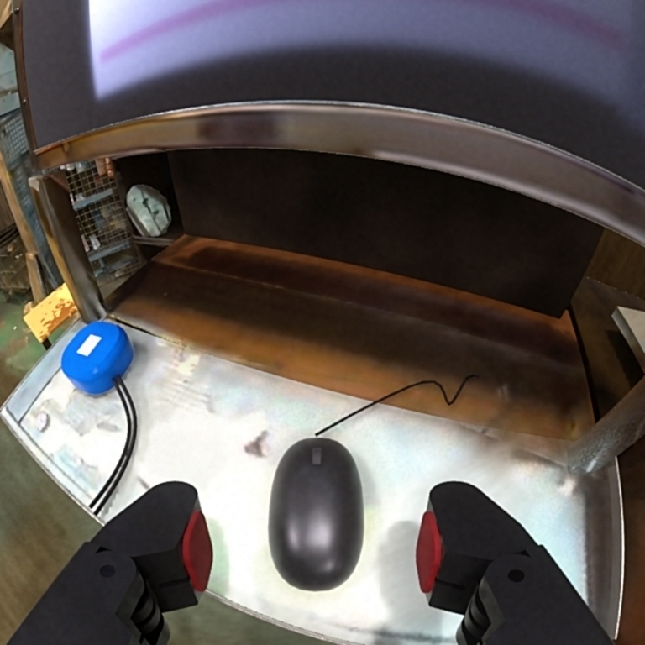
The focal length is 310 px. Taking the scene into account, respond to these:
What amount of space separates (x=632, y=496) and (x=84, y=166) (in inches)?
87.77

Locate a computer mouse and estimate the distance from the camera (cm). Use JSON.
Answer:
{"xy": [302, 512], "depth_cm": 15.1}

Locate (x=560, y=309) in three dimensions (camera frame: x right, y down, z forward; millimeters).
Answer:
(288, -16, 304)

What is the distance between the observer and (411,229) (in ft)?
1.068

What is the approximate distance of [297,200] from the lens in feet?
1.159

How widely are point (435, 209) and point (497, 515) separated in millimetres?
286

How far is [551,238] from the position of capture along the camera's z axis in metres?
0.261

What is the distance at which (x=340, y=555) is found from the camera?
5.30 inches

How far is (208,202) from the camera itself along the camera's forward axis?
40.2 centimetres

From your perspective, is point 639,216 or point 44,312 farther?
point 44,312

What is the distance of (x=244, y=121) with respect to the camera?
0.414ft

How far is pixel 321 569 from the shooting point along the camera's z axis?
12.9 centimetres

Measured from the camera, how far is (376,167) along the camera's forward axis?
0.293 m

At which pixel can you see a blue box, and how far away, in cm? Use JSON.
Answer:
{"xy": [100, 352], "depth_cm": 23.8}

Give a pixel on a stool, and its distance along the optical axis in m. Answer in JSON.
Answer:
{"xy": [58, 304], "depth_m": 1.127}

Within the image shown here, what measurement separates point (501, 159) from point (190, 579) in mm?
208

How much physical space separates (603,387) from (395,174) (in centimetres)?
35.5

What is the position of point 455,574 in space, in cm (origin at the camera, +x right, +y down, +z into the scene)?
(4.8, 9.1, 8.1)

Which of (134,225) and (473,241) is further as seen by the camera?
(134,225)

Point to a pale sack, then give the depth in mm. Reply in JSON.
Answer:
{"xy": [147, 201], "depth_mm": 1299}
